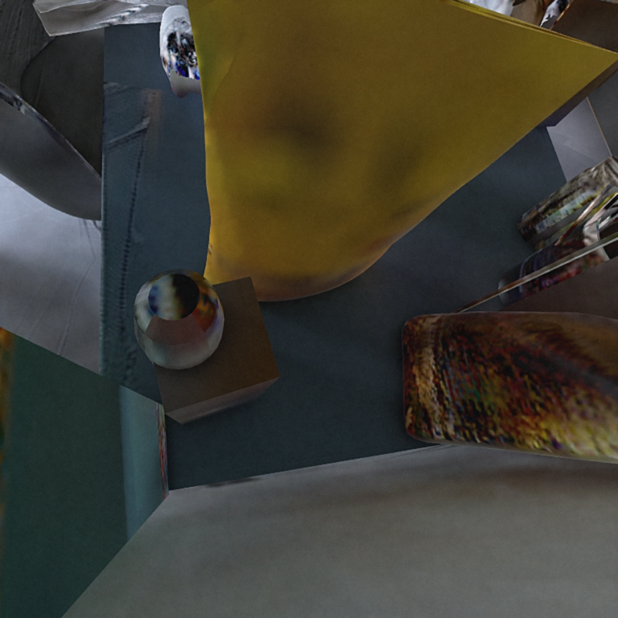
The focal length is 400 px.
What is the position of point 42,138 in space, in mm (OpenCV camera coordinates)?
(-310, -199, 460)

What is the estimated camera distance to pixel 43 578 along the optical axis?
10.3cm

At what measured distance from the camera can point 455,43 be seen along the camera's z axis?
18.2cm

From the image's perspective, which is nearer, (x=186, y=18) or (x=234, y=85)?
(x=234, y=85)

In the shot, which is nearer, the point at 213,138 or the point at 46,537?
the point at 46,537

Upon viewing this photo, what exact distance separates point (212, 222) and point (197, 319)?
4.84 inches

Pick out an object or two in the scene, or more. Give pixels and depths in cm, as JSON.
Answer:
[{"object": "brown box", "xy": [187, 393], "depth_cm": 22.5}, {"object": "thin brown rod", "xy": [498, 292], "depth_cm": 39.1}]

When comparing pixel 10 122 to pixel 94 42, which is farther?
pixel 94 42

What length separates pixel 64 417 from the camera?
127mm

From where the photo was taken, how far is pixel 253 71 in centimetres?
18.4

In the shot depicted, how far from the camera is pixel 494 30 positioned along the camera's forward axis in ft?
0.578

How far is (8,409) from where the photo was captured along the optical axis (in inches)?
3.68

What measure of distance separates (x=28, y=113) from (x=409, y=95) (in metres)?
0.435

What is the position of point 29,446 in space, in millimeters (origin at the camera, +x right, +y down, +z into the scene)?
(-72, 35, 102)

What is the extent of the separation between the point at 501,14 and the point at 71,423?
23.9 centimetres

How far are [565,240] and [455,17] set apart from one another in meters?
0.303

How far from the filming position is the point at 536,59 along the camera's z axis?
7.45 inches

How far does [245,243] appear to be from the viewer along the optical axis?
289 millimetres
